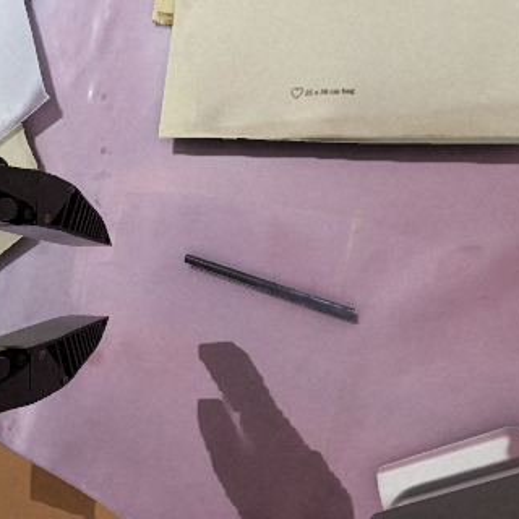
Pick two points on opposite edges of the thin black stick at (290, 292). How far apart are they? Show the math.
Actual span ≈ 13.9 cm
Opposite edges: (184, 257), (354, 314)
Span in pixels = sqrt((354 - 184)^2 + (314 - 257)^2) = 179 px
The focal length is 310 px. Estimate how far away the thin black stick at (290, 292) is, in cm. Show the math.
Distance from the camera = focal length * actual span / span in pixels = 310 * 13.9 / 179 = 24.1 cm
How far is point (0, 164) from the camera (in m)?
0.103
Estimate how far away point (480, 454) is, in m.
0.187
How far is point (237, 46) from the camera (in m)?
0.248
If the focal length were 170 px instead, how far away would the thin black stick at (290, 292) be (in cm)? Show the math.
Distance from the camera = focal length * actual span / span in pixels = 170 * 13.9 / 179 = 13.2 cm
